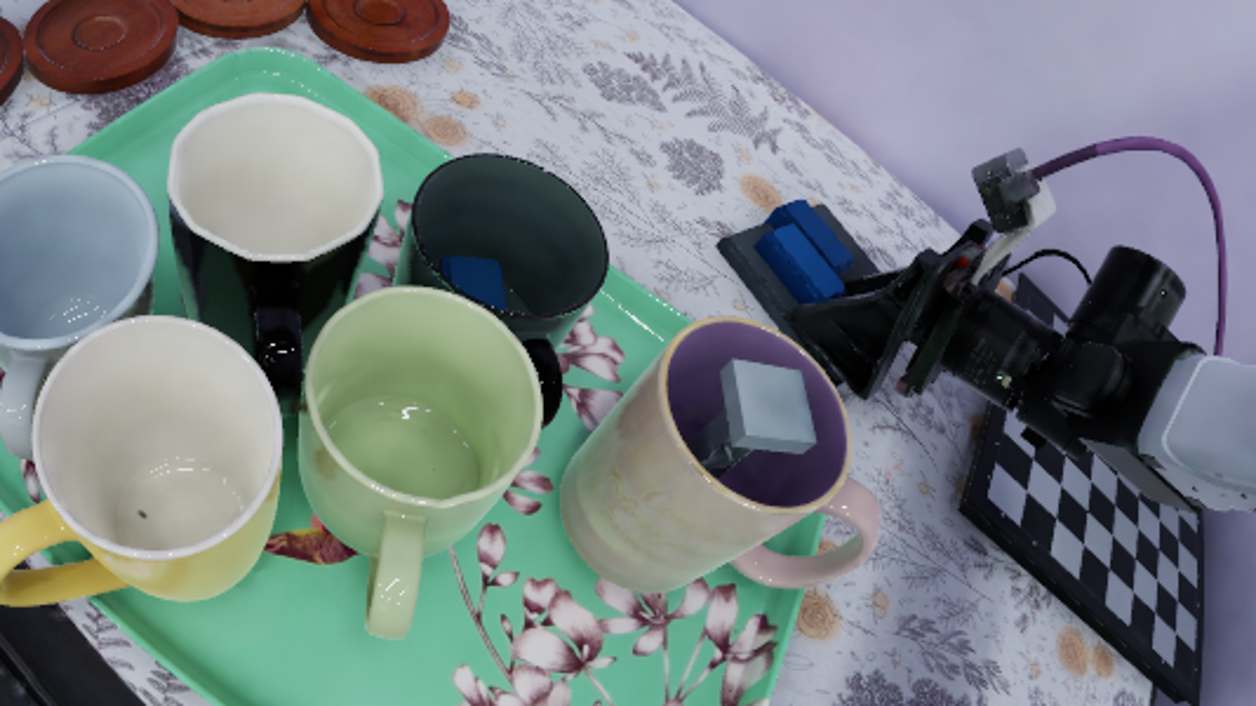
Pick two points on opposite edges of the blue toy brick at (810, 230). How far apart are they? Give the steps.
True size: about 6.7 cm
Opposite edges: (779, 207), (853, 262)
Size in pixels = sqrt((853 - 779)^2 + (262 - 207)^2) = 92 px
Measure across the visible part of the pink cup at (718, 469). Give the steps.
True size: about 10.1 cm
Opposite edges: (714, 317), (722, 564)
Size in pixels = sqrt((722 - 714)^2 + (564 - 317)^2) = 247 px
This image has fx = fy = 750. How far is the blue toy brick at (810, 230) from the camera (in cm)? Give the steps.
Distance = focal length * true size / size in pixels = 750 * 6.7 / 92 = 54.6 cm
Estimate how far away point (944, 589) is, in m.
0.42
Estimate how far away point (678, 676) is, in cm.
31.3
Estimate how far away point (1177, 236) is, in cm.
60.3
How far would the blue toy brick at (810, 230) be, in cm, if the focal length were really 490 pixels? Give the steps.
Distance = focal length * true size / size in pixels = 490 * 6.7 / 92 = 35.7 cm
